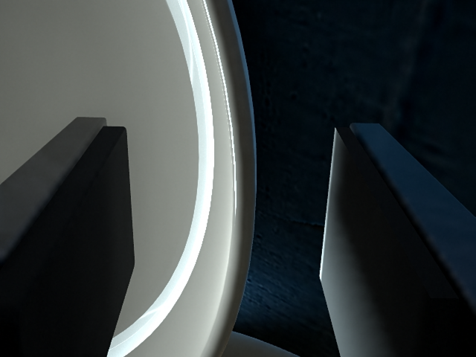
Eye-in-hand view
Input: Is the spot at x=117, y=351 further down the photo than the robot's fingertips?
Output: Yes
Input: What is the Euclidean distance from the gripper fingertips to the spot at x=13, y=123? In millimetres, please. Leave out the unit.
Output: 78
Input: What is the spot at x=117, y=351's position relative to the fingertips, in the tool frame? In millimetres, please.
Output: left by 30, down by 64 and forward by 40
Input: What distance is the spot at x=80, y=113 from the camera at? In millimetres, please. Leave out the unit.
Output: 123
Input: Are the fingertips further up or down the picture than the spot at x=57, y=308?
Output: Up
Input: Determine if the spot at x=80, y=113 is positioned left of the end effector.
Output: Yes
